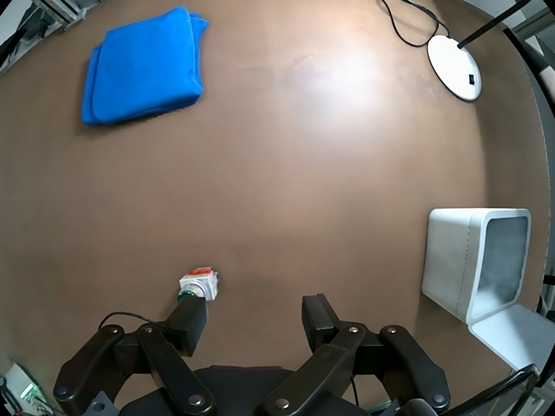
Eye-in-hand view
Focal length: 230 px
Input: What's the camera depth reading for the blue folded cloth seen at x=146, y=73, in cm?
Output: 25.3 centimeters
Input: Estimate the distance from the camera to the black desk lamp cable seen at x=425, y=10. [cm]
Output: 22.8 centimeters
Input: please estimate depth for the white box seen at x=474, y=249
[cm]
Output: 20.0 centimeters
Input: What's the camera depth reading for the white desk lamp seen at x=461, y=65, in cm?
Output: 26.2 centimeters
Input: need distance the blue folded cloth seen at x=146, y=73 to the white box seen at x=474, y=249
[cm]
Output: 48.1 centimeters
